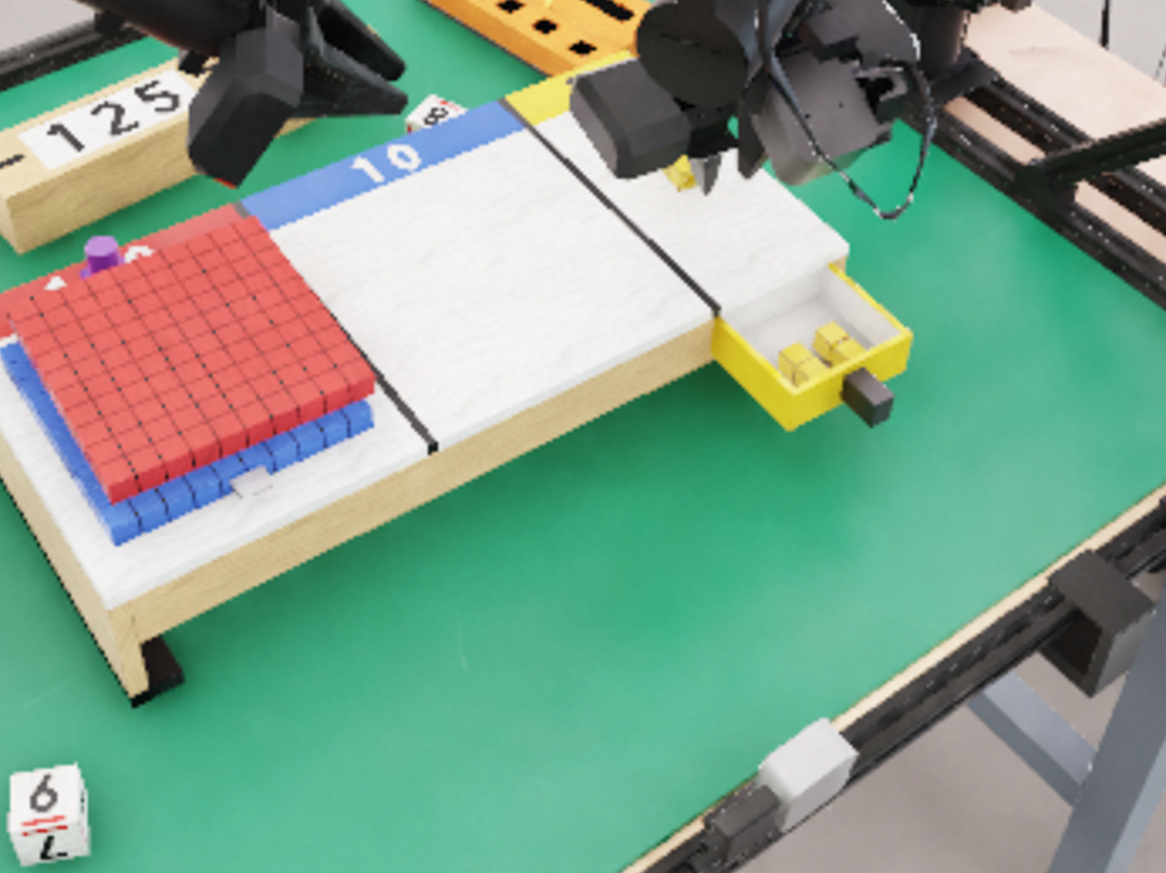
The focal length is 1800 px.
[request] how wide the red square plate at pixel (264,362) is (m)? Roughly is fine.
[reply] 0.14 m
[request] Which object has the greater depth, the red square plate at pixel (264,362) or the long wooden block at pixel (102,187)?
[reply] the long wooden block
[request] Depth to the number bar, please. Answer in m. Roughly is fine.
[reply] 1.17 m
